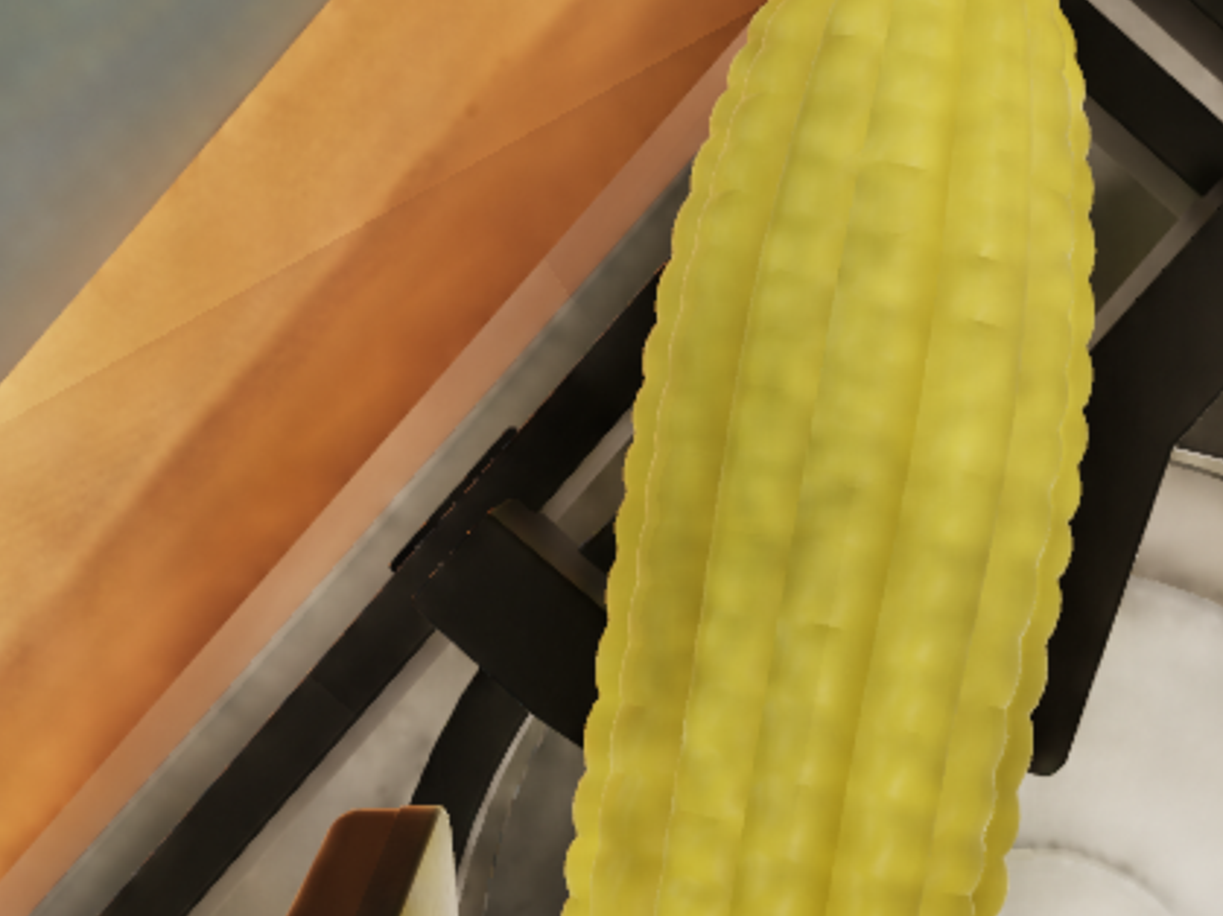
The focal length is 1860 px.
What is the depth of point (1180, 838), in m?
0.16
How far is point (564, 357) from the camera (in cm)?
16.8
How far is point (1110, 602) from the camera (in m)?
0.15
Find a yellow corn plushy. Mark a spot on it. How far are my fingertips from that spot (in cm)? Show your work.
Where the fingertips would meet: at (912, 898), depth ≈ 13.1 cm
Yellow corn plushy: at (900, 482), depth ≈ 12.3 cm
Ahead = object depth − fingertip depth = 12.3 − 13.1 = -0.8 cm
Right of the fingertips ≈ -0.1 cm
Down from the fingertips ≈ -3.0 cm
Straight-line distance = √(ahead² + right² + down²) = √((-0.8)² + (-0.1)² + (-3.0)²) = 3.1 cm
